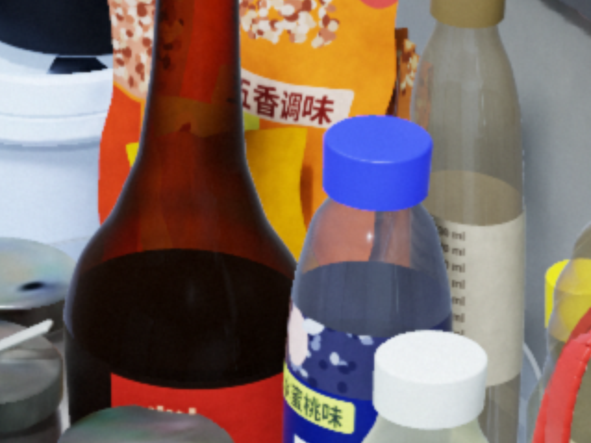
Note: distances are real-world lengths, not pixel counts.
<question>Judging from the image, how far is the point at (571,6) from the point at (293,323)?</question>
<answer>Roughly 0.18 metres</answer>
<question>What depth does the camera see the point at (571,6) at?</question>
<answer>Roughly 1.57 metres</answer>
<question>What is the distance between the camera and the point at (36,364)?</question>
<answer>Roughly 1.57 metres</answer>
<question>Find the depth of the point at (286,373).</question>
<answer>Roughly 1.51 metres</answer>
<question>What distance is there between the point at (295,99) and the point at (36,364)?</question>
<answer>Roughly 0.17 metres</answer>
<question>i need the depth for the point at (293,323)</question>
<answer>Roughly 1.50 metres</answer>
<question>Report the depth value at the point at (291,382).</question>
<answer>Roughly 1.51 metres</answer>
